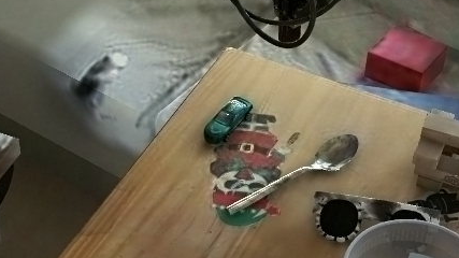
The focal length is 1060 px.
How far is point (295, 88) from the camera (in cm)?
120.3
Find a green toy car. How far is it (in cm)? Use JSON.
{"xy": [225, 117], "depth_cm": 113.6}
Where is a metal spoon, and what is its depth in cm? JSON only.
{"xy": [333, 153], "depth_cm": 111.8}
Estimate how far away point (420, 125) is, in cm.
116.3
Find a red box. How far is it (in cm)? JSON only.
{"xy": [403, 52], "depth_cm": 210.9}
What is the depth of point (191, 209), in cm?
105.7
